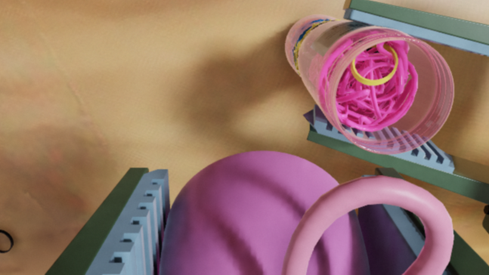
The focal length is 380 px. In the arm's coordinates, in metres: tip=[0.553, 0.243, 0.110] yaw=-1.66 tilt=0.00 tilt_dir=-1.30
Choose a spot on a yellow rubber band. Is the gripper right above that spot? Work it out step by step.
Yellow rubber band: pixel (388, 47)
Where the gripper would land: (250, 72)
Gap right in the image ≈ 0.044 m
Gap up in the image ≈ 0.027 m
Image right, in the arm's axes = (cos(yaw), sin(yaw)) = (cos(-1.66), sin(-1.66)) = (-0.089, -0.996)
Image up, in the arm's axes = (-sin(yaw), cos(yaw)) = (0.996, -0.089)
Move = gap right × image right + gap up × image up = 0.044 × (-0.089, -0.996) + 0.027 × (0.996, -0.089) = (0.023, -0.046) m
Target = tip + move = (0.553, 0.243) + (0.023, -0.046) = (0.576, 0.197) m
Distance to move = √(0.023² + (-0.046)²) = 0.051 m
Lined up (within 0.02 m)? 0.051 ≥ 0.02, so no
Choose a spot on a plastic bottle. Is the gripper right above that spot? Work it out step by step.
Plastic bottle: pixel (437, 90)
Where the gripper would land: (250, 72)
Gap right in the image ≈ 0.053 m
Gap up in the image ≈ 0.017 m, after correcting for the viewing angle (in raw pixels, the point is below the landing spot)
Image right, in the arm's axes = (cos(yaw), sin(yaw)) = (cos(-1.66), sin(-1.66)) = (-0.089, -0.996)
Image up, in the arm's axes = (-sin(yaw), cos(yaw)) = (0.996, -0.089)
Move = gap right × image right + gap up × image up = 0.053 × (-0.089, -0.996) + 0.017 × (0.996, -0.089) = (0.012, -0.054) m
Target = tip + move = (0.553, 0.243) + (0.012, -0.054) = (0.565, 0.189) m
Distance to move = √(0.012² + (-0.054)²) = 0.055 m
Lined up (within 0.02 m)? 0.055 ≥ 0.02, so no
